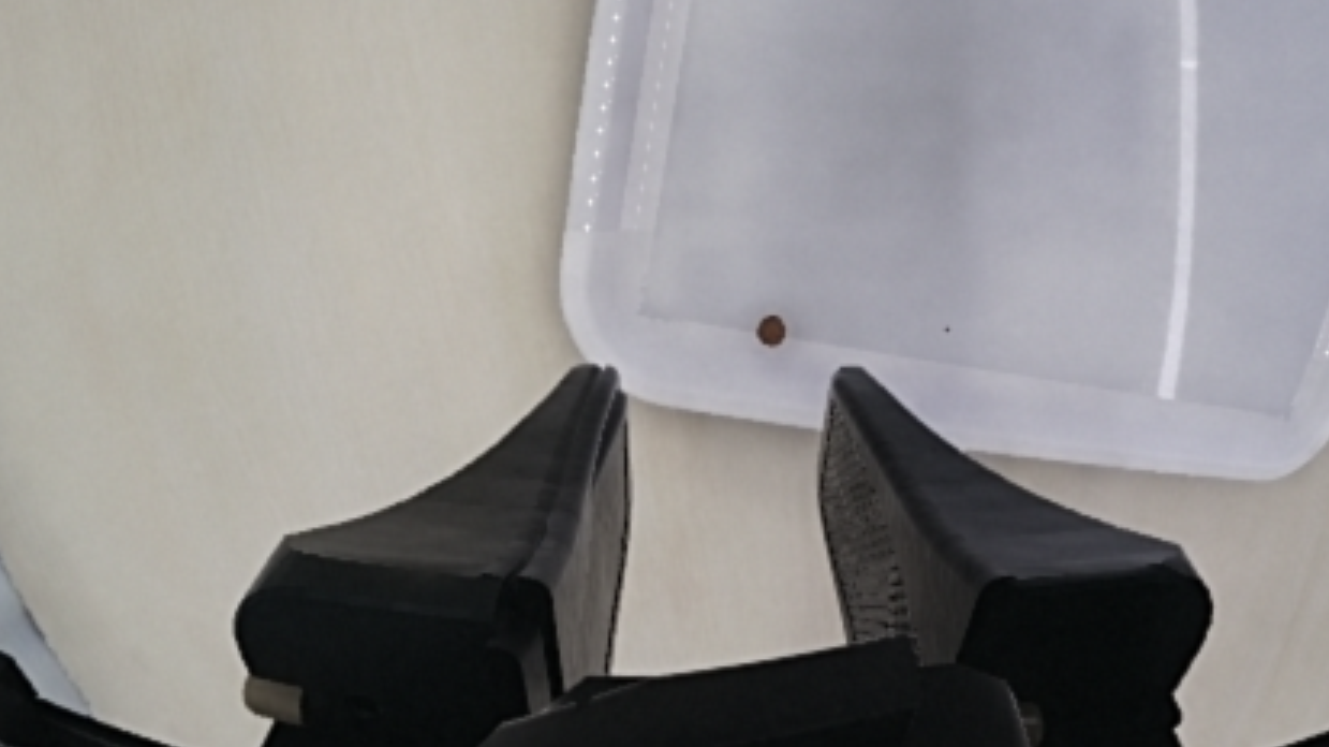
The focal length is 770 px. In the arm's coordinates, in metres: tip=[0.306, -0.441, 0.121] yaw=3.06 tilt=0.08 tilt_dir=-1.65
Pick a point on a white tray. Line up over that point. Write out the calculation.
White tray: at (1137, 69)
Spot straight below the gripper: (714, 280)
Gap right in the image ≈ 0.111 m
Gap up in the image ≈ 0.060 m
Image right, in the arm's axes = (cos(yaw), sin(yaw)) = (cos(3.06), sin(3.06)) = (-0.997, 0.082)
Image up, in the arm's axes = (-sin(yaw), cos(yaw)) = (-0.082, -0.997)
Move = gap right × image right + gap up × image up = 0.111 × (-0.997, 0.082) + 0.060 × (-0.082, -0.997) = (-0.116, -0.051) m
Goal = tip + move = (0.306, -0.441) + (-0.116, -0.051) = (0.190, -0.492) m
Length of the move = √((-0.116)² + (-0.051)²) = 0.127 m
Lined up before the move (within 0.02 m)? 0.127 ≥ 0.02, so no
